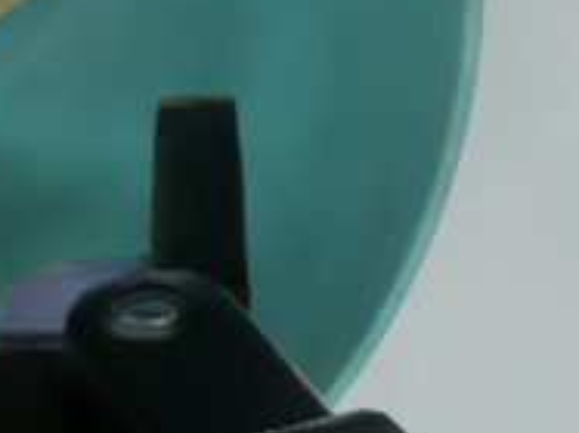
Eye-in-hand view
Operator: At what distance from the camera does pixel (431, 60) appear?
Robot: 203mm
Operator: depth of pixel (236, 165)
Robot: 148mm
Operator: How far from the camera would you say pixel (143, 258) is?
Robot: 140mm
